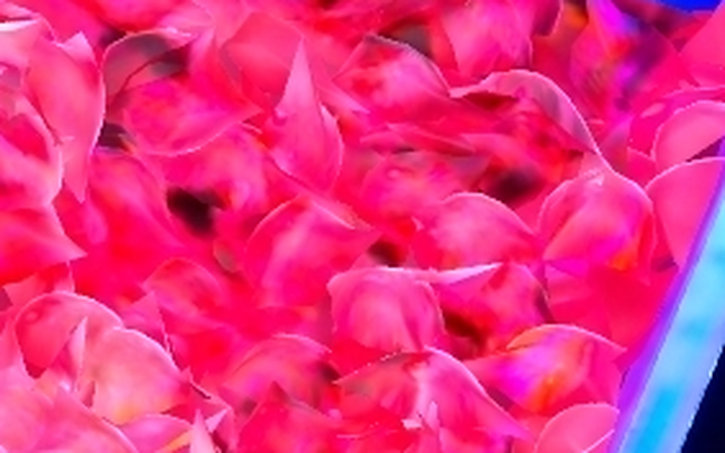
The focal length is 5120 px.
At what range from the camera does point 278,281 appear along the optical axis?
3.825 ft

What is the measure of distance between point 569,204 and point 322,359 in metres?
0.067

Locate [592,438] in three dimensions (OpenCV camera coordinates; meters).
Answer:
(0.051, 0.047, 1.135)

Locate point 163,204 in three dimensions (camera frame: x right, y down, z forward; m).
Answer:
(-0.046, -0.005, 1.174)

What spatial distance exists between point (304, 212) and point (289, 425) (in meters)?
0.059

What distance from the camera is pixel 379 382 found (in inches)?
44.78

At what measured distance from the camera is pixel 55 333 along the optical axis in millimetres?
1123

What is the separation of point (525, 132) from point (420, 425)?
0.094 m

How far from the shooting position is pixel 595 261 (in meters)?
1.163

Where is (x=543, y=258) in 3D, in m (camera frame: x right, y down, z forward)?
(0.041, 0.007, 1.160)

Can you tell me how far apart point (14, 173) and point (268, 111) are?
7.7 centimetres

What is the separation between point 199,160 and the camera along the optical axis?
1.177m

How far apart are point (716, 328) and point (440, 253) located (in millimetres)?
73

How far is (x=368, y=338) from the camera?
3.761 feet

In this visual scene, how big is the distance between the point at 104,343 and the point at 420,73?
4.67 inches

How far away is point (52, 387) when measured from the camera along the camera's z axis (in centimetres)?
111.1

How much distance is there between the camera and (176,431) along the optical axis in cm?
111.5

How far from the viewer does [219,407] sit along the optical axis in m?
1.115
